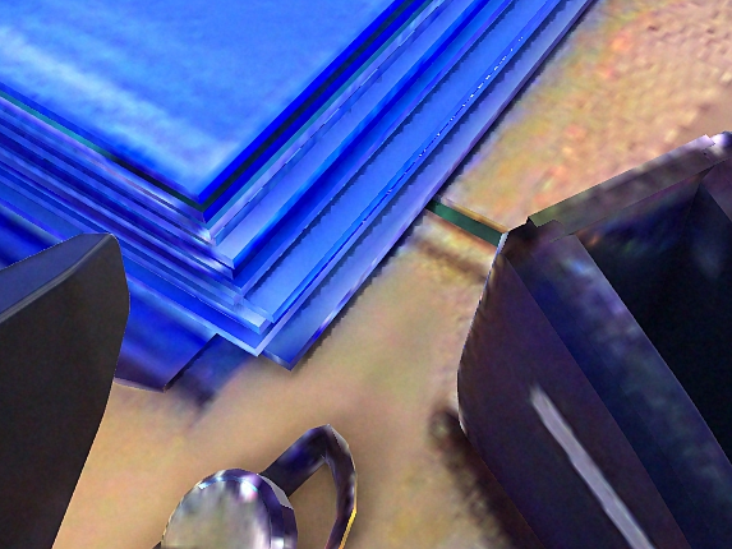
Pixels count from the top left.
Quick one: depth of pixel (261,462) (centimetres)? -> 27.8 centimetres
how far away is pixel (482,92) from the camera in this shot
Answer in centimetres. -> 36.0 centimetres
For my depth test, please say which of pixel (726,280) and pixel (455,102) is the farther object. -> pixel (455,102)
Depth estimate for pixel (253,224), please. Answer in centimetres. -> 26.9 centimetres
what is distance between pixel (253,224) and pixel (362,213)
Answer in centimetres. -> 4.3 centimetres
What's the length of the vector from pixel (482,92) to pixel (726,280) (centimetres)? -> 16.1 centimetres
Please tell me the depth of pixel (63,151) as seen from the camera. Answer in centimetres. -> 27.4 centimetres
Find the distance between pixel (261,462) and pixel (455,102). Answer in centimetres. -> 14.2 centimetres
